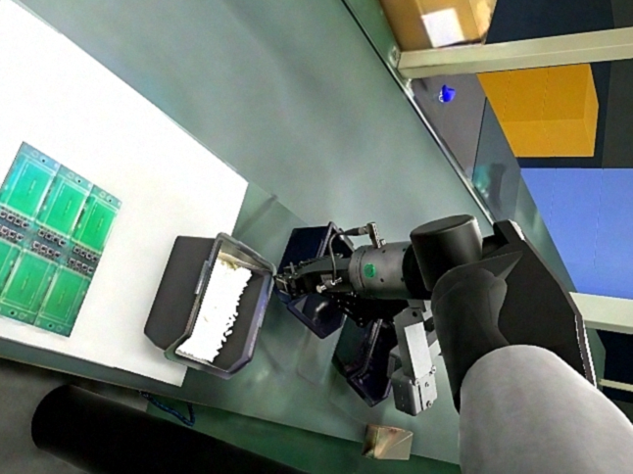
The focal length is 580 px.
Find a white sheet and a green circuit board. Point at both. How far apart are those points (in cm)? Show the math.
White sheet: pixel (35, 71), depth ≈ 57.4 cm
Green circuit board: pixel (72, 263), depth ≈ 60.4 cm
Offset in the image plane ≈ 19.4 cm
Depth offset = 60.4 − 57.4 = 3.0 cm
Straight-line distance = √(offset in the image plane² + depth offset²) = √(19.4² + 3.0²) = 19.6 cm
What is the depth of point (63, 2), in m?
0.604
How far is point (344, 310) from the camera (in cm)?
87.8
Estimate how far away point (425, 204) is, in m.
1.428
